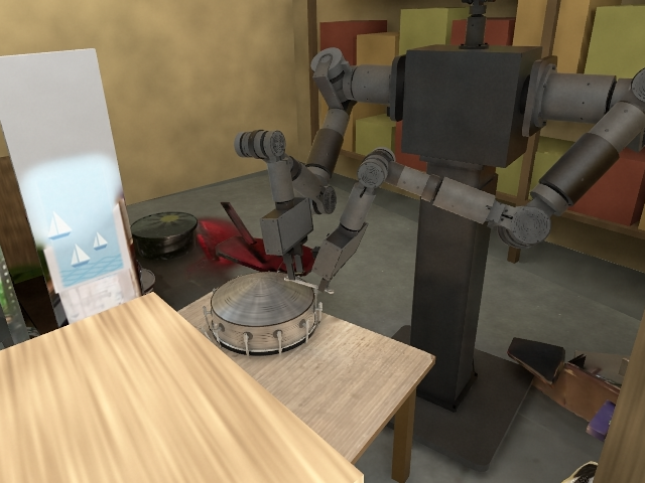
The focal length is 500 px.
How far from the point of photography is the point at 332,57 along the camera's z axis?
1396 millimetres

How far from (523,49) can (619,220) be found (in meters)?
1.250

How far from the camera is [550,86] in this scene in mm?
1122

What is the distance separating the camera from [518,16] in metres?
2.156

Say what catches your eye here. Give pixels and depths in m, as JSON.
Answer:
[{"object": "drum", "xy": [277, 312], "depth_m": 1.225}]

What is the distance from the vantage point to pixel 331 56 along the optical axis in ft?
4.592

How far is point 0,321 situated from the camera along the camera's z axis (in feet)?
4.150

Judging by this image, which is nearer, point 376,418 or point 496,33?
point 376,418

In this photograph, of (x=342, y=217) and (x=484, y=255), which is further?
(x=484, y=255)

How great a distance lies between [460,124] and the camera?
4.021ft

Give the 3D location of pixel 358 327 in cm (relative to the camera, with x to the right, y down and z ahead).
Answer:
(9.4, 22.7, 133.6)

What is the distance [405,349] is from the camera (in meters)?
1.249

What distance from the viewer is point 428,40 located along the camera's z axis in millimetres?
2520

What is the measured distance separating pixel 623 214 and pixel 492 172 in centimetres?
105.5

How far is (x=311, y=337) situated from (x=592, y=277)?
1649 mm

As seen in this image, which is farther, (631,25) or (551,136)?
(551,136)

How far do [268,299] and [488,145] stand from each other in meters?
0.642

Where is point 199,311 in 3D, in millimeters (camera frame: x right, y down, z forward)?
(-350, 199, 1416)
